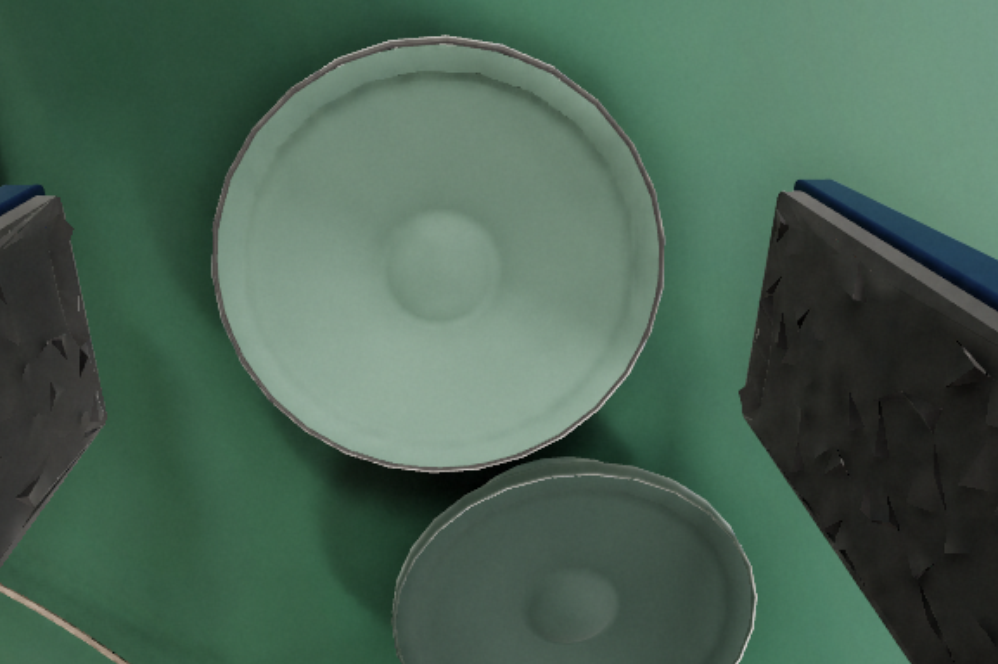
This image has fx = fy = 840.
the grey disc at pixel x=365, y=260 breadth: 5.1cm
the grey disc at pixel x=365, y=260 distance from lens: 9.8cm
